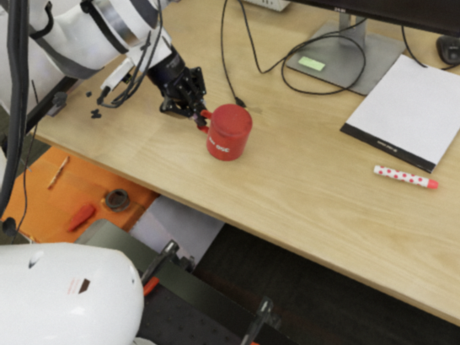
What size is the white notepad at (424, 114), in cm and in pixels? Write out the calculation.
Actual span: about 21.5 cm
Edge pixels: (375, 86), (457, 132)
Span in pixels = sqrt((457 - 375)^2 + (132 - 86)^2) = 94 px
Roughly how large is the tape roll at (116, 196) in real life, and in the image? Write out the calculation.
Actual span: about 5.9 cm
Edge pixels: (109, 208), (126, 192)
Span in pixels = sqrt((126 - 109)^2 + (208 - 192)^2) = 23 px
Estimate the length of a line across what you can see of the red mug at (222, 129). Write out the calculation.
Actual span: about 12.0 cm
Edge pixels: (214, 157), (231, 103)
Span in pixels = sqrt((231 - 214)^2 + (157 - 103)^2) = 57 px
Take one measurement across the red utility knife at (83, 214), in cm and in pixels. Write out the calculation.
Actual span: about 8.3 cm
Edge pixels: (71, 231), (91, 205)
Span in pixels = sqrt((91 - 71)^2 + (231 - 205)^2) = 33 px
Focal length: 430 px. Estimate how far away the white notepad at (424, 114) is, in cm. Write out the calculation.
Distance from the camera = focal length * actual span / span in pixels = 430 * 21.5 / 94 = 98.4 cm
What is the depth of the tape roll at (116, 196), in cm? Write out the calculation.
Distance from the camera = focal length * actual span / span in pixels = 430 * 5.9 / 23 = 110.3 cm
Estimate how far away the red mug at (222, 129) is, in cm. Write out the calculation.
Distance from the camera = focal length * actual span / span in pixels = 430 * 12.0 / 57 = 90.5 cm
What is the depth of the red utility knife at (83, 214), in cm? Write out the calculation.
Distance from the camera = focal length * actual span / span in pixels = 430 * 8.3 / 33 = 108.2 cm
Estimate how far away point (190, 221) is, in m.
1.43
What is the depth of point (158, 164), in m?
0.96
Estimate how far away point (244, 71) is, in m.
1.14
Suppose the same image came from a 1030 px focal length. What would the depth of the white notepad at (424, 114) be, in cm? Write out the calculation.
Distance from the camera = focal length * actual span / span in pixels = 1030 * 21.5 / 94 = 235.6 cm
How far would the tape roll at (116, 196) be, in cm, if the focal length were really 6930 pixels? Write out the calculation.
Distance from the camera = focal length * actual span / span in pixels = 6930 * 5.9 / 23 = 1777.7 cm
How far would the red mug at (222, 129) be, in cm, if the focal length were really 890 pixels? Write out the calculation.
Distance from the camera = focal length * actual span / span in pixels = 890 * 12.0 / 57 = 187.4 cm
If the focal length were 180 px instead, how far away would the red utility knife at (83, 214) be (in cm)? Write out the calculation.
Distance from the camera = focal length * actual span / span in pixels = 180 * 8.3 / 33 = 45.3 cm
